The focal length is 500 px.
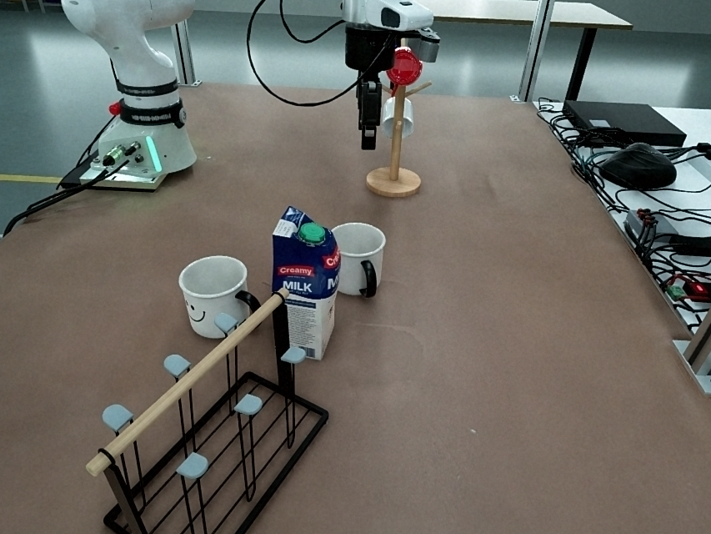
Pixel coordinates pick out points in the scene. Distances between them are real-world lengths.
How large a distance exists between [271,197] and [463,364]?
22.67 inches

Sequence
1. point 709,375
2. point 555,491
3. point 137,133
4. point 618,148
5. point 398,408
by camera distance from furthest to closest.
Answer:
point 618,148
point 137,133
point 709,375
point 398,408
point 555,491

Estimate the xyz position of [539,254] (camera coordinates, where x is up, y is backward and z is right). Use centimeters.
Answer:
(2.5, -94.1, 35.2)

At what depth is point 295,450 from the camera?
60.6 centimetres

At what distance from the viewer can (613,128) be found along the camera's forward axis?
1323 millimetres

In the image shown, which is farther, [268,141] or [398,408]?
[268,141]

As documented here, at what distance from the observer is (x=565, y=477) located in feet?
1.922

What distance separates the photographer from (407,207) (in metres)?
1.065

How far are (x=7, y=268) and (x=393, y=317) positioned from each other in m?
0.664

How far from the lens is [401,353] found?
732 millimetres

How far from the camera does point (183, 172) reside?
116.2 centimetres

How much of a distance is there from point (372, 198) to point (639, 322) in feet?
1.865

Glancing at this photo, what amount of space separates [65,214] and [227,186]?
0.323 m

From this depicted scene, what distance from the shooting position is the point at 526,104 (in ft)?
5.303

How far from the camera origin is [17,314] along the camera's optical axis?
2.545ft

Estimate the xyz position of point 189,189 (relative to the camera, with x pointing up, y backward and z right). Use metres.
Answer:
(0.171, -1.097, -0.366)
